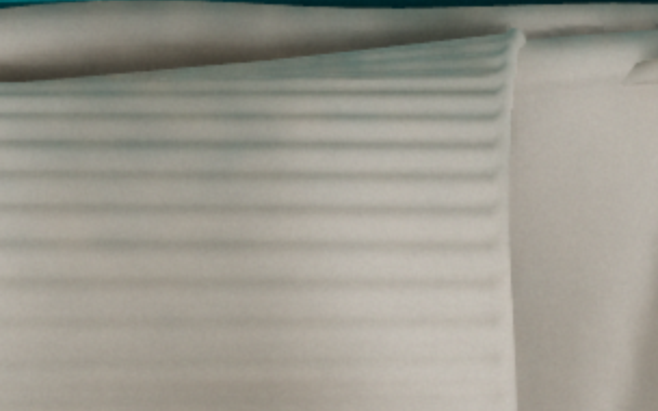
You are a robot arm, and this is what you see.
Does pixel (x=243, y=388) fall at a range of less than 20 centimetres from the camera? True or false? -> true
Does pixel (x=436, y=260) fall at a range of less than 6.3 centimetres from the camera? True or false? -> false
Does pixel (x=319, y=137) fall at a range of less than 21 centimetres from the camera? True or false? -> true
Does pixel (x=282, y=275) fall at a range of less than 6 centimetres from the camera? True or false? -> false
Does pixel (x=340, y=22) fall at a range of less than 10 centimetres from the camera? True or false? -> false
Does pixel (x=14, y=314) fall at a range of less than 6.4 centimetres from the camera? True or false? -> false
